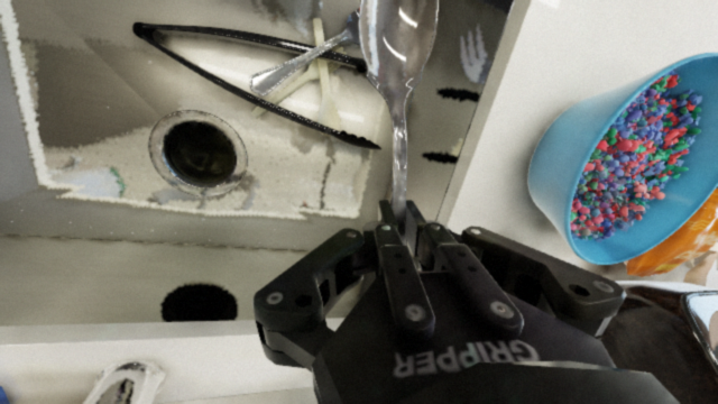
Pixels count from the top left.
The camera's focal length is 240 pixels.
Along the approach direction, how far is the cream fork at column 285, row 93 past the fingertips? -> about 7.9 inches
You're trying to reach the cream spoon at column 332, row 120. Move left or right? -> left
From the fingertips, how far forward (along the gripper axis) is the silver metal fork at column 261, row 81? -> about 6.4 inches
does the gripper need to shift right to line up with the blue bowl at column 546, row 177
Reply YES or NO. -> YES
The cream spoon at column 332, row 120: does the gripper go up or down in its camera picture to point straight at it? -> up
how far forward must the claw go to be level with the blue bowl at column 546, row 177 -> about 1.9 inches
